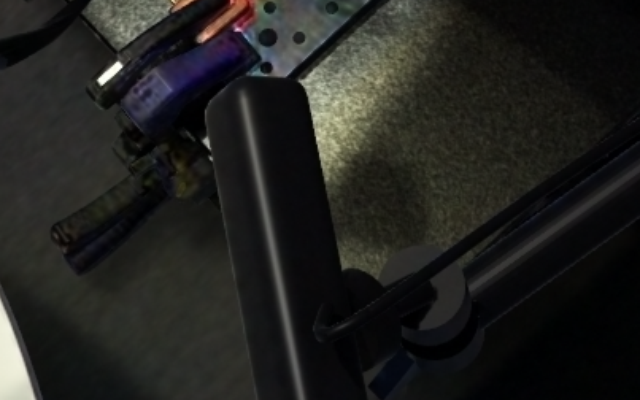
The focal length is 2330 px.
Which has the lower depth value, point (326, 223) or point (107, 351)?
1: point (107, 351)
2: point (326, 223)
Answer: 2: point (326, 223)
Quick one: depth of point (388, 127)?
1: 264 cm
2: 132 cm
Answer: 2: 132 cm
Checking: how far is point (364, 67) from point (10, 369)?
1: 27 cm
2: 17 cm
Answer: 1: 27 cm
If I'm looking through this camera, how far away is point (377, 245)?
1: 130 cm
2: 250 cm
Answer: 1: 130 cm
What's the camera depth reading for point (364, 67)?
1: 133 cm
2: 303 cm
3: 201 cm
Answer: 1: 133 cm
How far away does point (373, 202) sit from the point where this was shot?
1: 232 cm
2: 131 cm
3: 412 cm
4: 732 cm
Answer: 2: 131 cm
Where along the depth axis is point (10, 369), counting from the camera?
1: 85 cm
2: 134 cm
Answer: 2: 134 cm
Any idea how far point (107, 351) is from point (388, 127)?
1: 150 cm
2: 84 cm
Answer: 2: 84 cm
